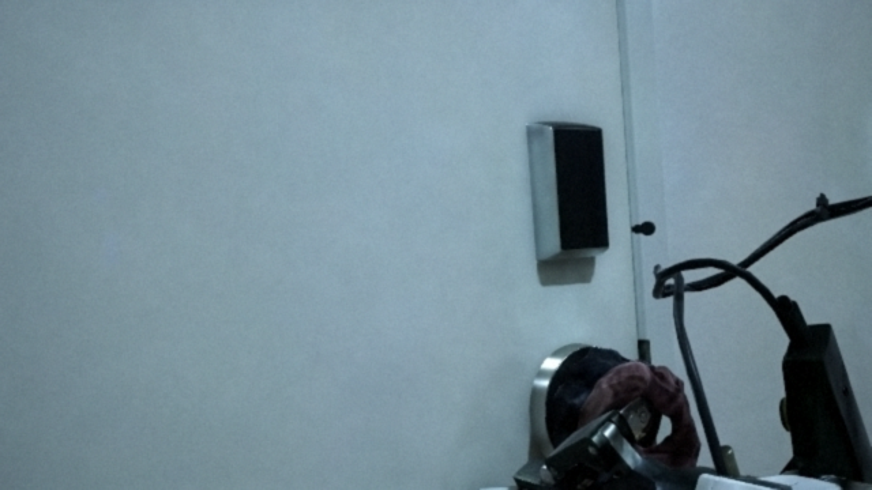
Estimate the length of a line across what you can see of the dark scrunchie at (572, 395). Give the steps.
Real span ≈ 6.7 cm
Edge pixels: (554, 421), (614, 350)
Span in the image = √((614 - 554)² + (421 - 350)²) = 93 px
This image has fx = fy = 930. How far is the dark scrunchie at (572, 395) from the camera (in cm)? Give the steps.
Depth = focal length × real span / span in the image = 930 × 6.7 / 93 = 67.0 cm
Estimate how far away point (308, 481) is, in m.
0.550
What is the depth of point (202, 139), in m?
0.519
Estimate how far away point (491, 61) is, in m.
0.643
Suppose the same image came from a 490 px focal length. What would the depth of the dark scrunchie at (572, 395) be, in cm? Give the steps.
Depth = focal length × real span / span in the image = 490 × 6.7 / 93 = 35.3 cm
